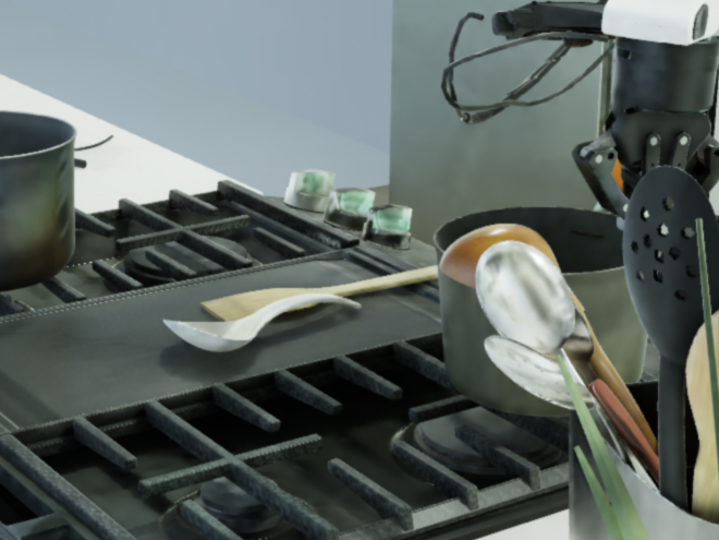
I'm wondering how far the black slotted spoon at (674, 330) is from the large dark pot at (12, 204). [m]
0.82 metres
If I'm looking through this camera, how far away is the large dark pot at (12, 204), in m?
1.62 metres
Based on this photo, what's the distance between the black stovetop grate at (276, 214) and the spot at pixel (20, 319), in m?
0.38 metres
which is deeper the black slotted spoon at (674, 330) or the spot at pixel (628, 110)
the spot at pixel (628, 110)
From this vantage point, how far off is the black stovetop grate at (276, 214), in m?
1.91 metres
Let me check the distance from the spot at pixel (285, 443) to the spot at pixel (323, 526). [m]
0.13 metres
